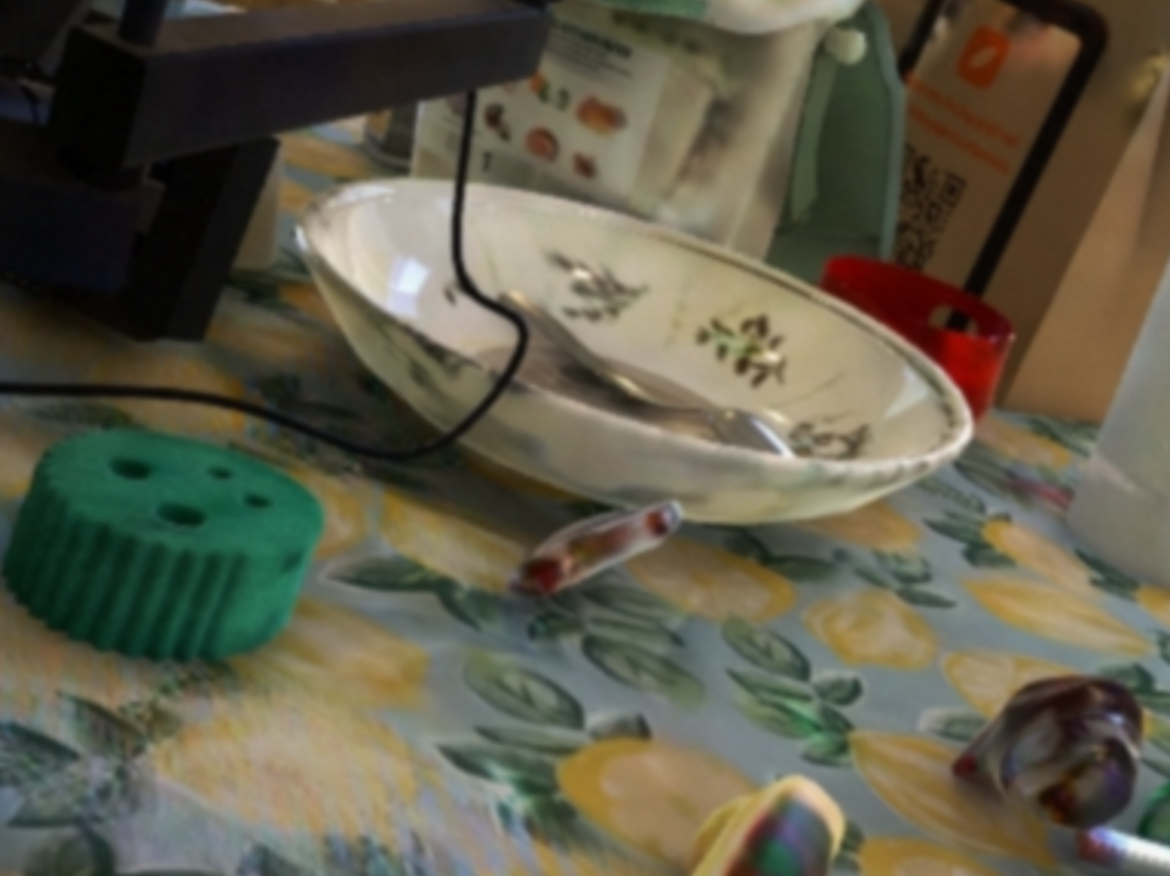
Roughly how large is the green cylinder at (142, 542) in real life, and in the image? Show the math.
Real span ≈ 9.3 cm
Edges: (24, 499), (296, 599)
Apparent span = √((296 − 24)² + (599 − 499)²) = 290 px
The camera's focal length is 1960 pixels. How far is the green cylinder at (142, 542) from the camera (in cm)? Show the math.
Distance from the camera = focal length × real span / apparent span = 1960 × 9.3 / 290 = 62.9 cm
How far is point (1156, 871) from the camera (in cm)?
72.3
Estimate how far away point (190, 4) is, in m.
1.531
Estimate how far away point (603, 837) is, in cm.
62.8
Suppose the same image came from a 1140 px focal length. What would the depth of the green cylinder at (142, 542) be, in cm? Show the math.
Distance from the camera = focal length × real span / apparent span = 1140 × 9.3 / 290 = 36.6 cm
